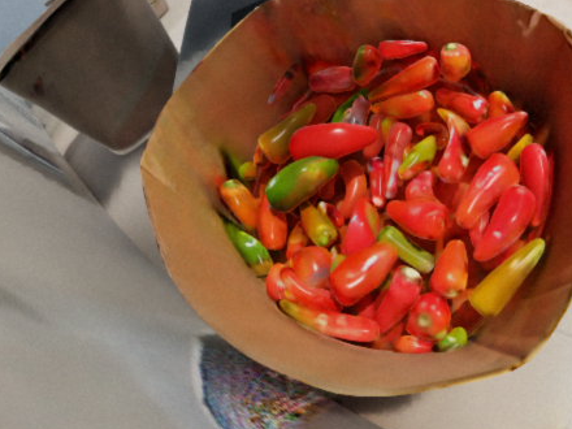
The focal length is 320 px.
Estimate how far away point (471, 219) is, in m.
0.261
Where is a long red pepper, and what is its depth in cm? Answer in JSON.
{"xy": [350, 134], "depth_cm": 32.5}
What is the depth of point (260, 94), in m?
0.407
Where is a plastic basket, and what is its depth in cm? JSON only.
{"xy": [91, 61], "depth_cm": 53.9}
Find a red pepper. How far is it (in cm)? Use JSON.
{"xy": [511, 222], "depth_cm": 22.4}
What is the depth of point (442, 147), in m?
0.329
